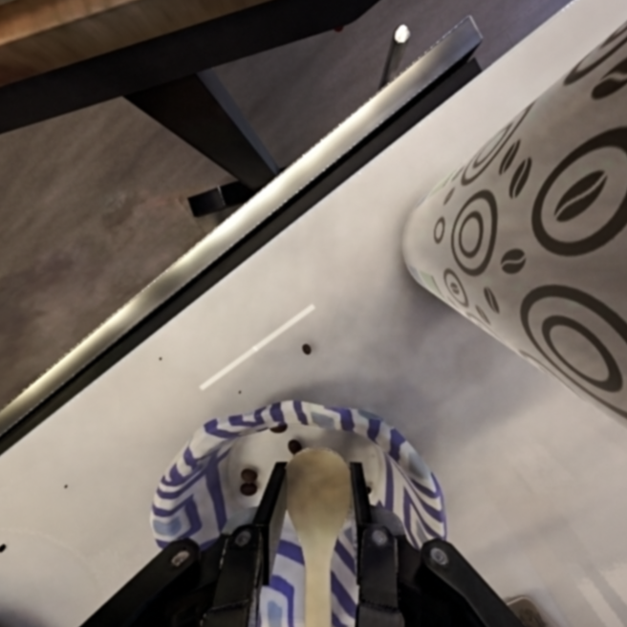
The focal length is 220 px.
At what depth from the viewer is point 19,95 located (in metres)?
0.244

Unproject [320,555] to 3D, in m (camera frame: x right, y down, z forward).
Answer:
(0.006, 0.120, 0.126)

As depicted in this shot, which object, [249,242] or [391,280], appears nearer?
[391,280]

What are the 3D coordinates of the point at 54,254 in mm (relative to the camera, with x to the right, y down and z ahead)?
(-1118, -281, 1063)

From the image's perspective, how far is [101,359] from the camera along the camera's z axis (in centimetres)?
22.1

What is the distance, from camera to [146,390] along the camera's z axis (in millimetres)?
154

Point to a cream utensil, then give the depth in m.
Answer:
(324, 492), 0.129 m

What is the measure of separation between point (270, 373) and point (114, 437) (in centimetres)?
11.4

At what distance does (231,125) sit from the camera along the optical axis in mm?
367

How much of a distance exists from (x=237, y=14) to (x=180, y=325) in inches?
11.88

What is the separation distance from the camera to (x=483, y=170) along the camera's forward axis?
0.042m

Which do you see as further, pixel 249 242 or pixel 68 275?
pixel 68 275

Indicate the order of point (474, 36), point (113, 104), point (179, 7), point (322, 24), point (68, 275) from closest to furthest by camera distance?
point (474, 36), point (179, 7), point (322, 24), point (113, 104), point (68, 275)

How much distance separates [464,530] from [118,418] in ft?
0.816

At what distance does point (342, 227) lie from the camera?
0.112 meters

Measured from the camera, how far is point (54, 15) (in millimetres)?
176

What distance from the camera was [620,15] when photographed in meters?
0.072

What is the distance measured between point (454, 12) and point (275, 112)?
0.732m
